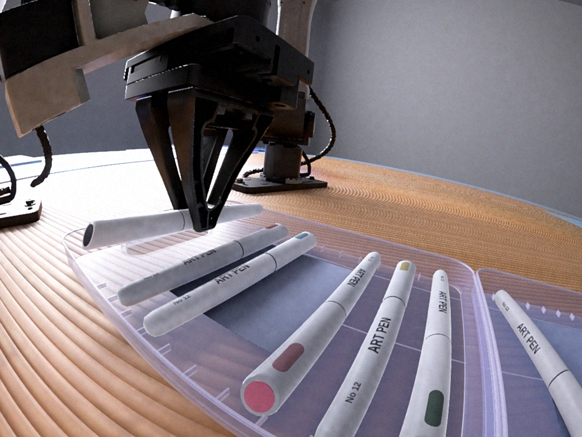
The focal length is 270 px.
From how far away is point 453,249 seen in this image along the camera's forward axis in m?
0.23

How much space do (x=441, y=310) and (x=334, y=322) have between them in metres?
0.05

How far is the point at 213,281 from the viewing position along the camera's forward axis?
11.1 cm

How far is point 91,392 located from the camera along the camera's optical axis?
5.5 cm

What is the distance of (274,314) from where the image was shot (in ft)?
0.37

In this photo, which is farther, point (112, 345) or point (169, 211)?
point (169, 211)

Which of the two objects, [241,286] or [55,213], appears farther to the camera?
[55,213]

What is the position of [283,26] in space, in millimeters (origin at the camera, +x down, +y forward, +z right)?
(-278, 318, -10)

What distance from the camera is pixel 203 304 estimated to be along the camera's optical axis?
3.93 inches

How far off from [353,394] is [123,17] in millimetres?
160

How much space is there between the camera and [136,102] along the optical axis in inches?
4.68

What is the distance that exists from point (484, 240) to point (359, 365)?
0.969 ft

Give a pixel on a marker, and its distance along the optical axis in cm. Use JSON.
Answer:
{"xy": [245, 209], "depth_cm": 18.2}

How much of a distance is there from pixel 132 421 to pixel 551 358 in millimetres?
154

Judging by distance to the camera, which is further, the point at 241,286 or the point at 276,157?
the point at 276,157

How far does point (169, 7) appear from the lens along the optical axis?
0.10 m

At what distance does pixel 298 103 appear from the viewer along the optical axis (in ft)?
1.19

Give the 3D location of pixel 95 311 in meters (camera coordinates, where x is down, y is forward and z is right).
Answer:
(0.042, 0.092, -0.088)
